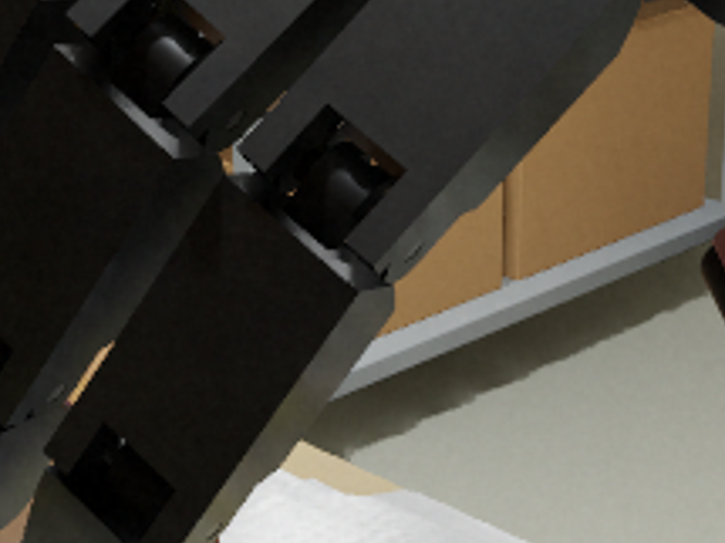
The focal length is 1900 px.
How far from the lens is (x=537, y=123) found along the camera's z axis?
11.38 inches

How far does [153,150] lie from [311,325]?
3.7 cm

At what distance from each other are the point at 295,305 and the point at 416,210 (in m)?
0.02

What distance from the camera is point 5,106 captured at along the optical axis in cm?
31.1

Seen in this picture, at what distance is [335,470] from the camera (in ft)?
2.10

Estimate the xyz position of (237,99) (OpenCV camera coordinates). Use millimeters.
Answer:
(-19, -26, 288)

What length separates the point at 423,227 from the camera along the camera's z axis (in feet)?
0.92

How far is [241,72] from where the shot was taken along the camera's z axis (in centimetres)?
28.3

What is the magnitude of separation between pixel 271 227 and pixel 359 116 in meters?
0.02

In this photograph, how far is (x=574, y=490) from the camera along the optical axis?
218.6cm

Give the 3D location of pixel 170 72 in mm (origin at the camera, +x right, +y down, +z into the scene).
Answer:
(-29, -30, 290)

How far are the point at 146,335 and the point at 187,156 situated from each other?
0.093 feet

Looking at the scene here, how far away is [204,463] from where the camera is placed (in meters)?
0.29

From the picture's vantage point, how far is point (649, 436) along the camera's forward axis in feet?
7.59

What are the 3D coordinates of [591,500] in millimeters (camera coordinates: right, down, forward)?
(261, 261, 2163)

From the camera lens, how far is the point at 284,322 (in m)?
0.28
